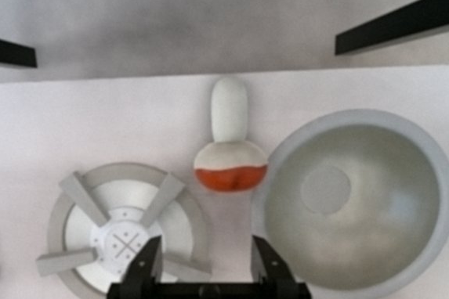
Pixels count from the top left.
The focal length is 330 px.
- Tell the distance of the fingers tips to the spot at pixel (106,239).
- 3.6 in
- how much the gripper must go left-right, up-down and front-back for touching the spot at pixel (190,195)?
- left by 0.4 in, up by 0.8 in and forward by 2.0 in
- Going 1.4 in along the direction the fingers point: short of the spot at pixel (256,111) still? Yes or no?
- yes
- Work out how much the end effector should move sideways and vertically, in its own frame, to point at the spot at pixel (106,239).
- left by 3.0 in and down by 0.6 in
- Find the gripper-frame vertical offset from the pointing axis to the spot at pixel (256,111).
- up by 3.3 in
